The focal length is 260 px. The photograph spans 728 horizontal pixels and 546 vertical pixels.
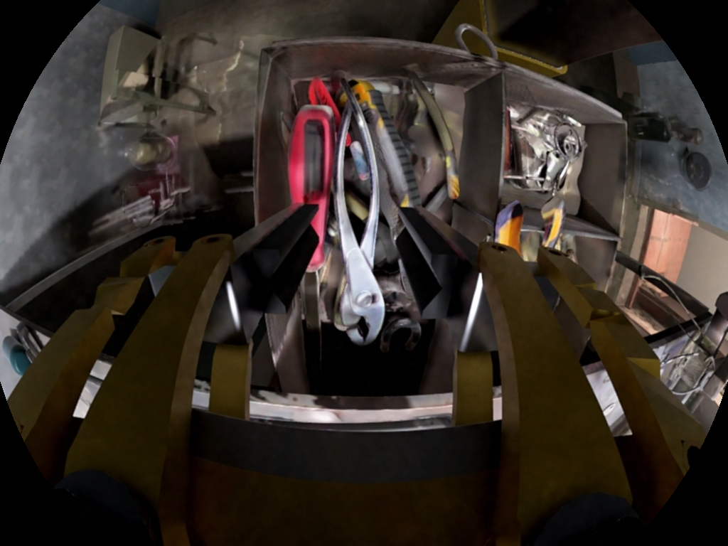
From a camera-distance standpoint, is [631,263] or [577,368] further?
[631,263]

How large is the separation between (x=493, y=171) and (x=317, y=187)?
116 millimetres

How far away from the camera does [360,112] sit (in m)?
0.14

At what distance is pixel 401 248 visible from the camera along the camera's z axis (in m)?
0.12

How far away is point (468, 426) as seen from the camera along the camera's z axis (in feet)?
0.07

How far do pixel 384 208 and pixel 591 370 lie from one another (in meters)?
0.22

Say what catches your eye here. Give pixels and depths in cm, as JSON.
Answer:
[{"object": "slip joint pliers", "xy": [366, 303], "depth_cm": 20.3}, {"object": "long curved handle", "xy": [451, 162], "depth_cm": 17.6}]

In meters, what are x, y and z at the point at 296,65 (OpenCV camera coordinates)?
(-0.051, -0.155, 0.147)

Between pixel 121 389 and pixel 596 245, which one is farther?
pixel 596 245

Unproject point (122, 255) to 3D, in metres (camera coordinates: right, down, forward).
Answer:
(-1.127, -0.081, 0.852)

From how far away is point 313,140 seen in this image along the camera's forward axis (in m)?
0.14

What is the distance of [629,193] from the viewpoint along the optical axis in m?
0.95

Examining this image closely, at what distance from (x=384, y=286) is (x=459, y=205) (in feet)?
0.31

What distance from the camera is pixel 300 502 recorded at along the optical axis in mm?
14

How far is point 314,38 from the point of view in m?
0.11

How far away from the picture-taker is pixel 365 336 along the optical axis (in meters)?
0.26

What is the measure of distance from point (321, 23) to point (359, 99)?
1.11 metres

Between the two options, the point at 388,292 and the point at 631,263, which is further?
the point at 631,263
